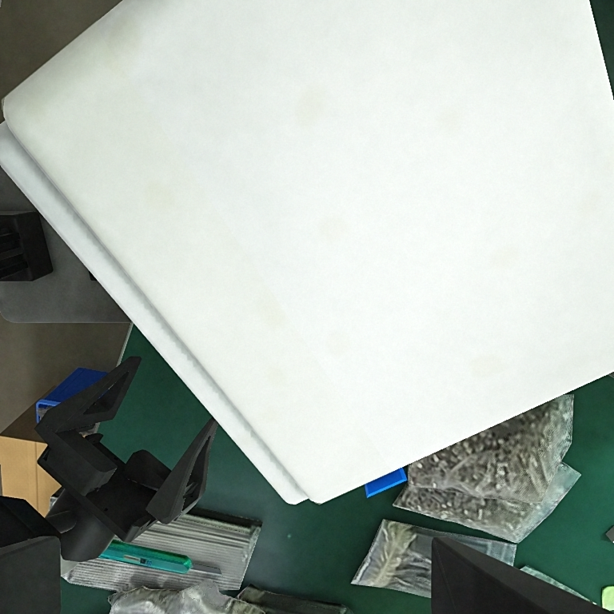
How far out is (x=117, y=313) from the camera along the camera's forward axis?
1.007 m

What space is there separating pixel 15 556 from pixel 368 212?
10.7 centimetres

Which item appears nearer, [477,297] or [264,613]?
[477,297]

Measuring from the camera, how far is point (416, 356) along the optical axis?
13.1cm

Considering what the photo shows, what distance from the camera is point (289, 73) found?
9.9 cm

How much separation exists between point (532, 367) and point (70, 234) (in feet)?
0.545

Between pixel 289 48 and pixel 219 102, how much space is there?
0.023 metres

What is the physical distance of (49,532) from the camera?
229 mm

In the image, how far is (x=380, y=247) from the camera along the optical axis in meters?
0.117

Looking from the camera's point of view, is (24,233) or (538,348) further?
(24,233)

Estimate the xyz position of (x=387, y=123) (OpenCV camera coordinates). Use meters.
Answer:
(0.023, -0.052, 0.104)

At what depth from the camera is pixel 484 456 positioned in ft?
1.480

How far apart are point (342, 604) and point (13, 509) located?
62.5 cm

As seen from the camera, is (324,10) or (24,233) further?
(24,233)

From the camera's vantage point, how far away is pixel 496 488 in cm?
46.6

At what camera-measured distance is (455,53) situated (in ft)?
0.322

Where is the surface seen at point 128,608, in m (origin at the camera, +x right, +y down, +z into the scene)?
(-0.254, 0.429, 0.519)
